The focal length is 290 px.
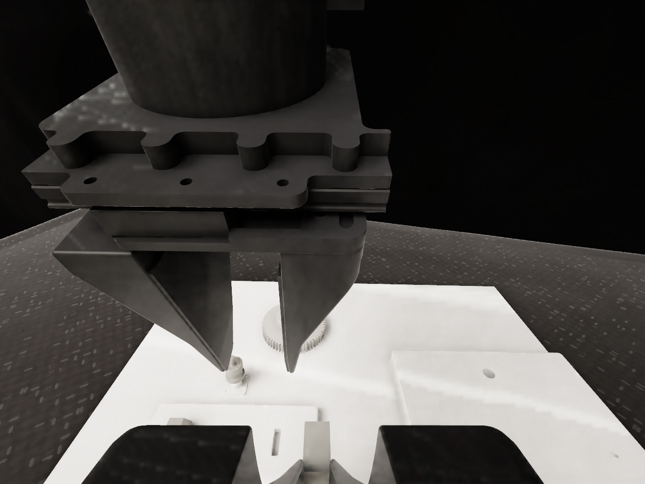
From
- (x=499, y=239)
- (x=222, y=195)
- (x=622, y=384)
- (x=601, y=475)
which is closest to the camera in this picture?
(x=222, y=195)

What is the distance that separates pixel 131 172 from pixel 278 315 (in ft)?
0.767

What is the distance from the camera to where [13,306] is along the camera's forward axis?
320mm

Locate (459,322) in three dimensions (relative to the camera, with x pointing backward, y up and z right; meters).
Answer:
(-0.305, -0.085, 0.144)

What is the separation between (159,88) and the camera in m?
0.065

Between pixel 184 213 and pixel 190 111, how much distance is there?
0.080 feet

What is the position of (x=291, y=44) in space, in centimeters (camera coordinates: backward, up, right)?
(-6.5, 4.4, -0.7)

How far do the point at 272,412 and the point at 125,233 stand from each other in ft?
0.627

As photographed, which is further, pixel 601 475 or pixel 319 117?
pixel 601 475

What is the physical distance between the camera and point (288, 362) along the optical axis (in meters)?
0.117

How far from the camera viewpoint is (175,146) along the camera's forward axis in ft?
0.207

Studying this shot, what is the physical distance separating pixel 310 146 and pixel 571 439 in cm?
26.2

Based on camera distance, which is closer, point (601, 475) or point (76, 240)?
point (76, 240)

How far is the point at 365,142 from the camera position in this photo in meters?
0.065

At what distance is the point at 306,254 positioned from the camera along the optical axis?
0.226 ft

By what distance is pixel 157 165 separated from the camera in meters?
0.062

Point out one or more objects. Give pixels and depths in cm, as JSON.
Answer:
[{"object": "small grey stepped cylinder", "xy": [235, 362], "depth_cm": 22.4}]

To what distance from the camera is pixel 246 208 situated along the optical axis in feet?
0.224
